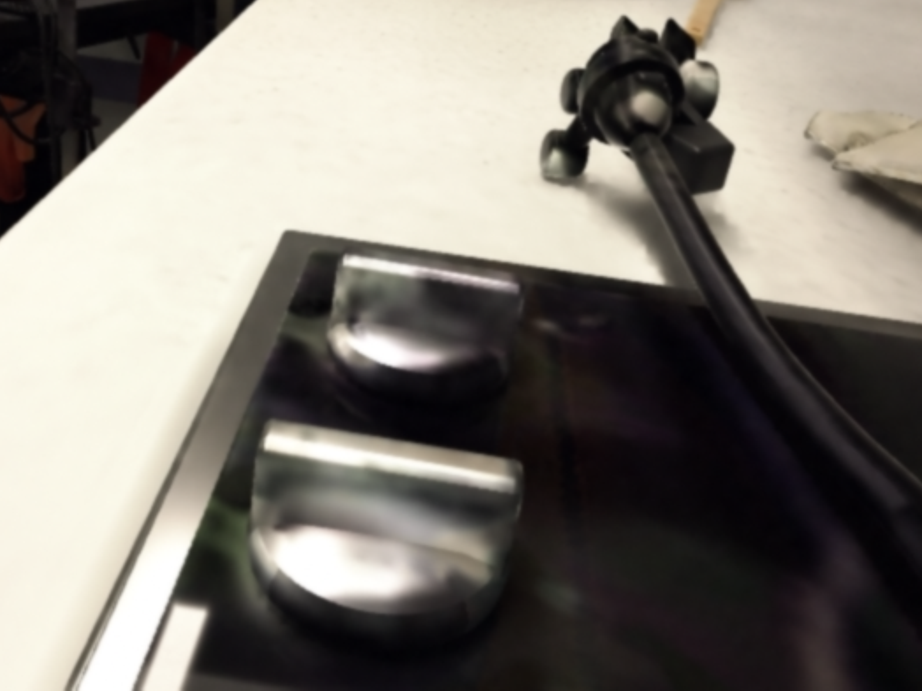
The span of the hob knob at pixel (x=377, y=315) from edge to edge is four centimetres.
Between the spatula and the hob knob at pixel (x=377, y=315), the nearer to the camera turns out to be the hob knob.
